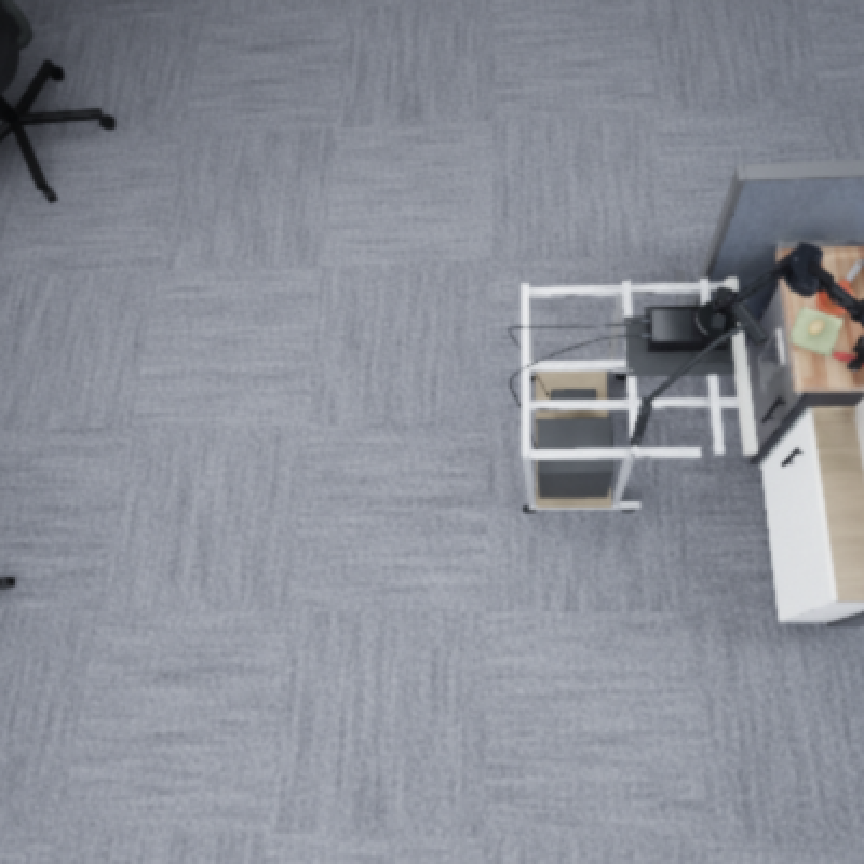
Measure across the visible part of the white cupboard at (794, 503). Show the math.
True size ≈ 46.2 cm
Endpoints: (786, 436), (808, 611)
Apparent size = √((808 - 786)² + (611 - 436)²) = 176 px
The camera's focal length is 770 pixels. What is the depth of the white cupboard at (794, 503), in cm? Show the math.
Depth = focal length · true size / apparent size = 770 · 46.2 / 176 = 202.1 cm
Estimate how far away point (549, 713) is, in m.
2.191
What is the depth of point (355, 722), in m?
2.221
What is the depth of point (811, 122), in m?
2.796
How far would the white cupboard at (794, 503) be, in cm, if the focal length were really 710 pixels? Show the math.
Depth = focal length · true size / apparent size = 710 · 46.2 / 176 = 186.4 cm
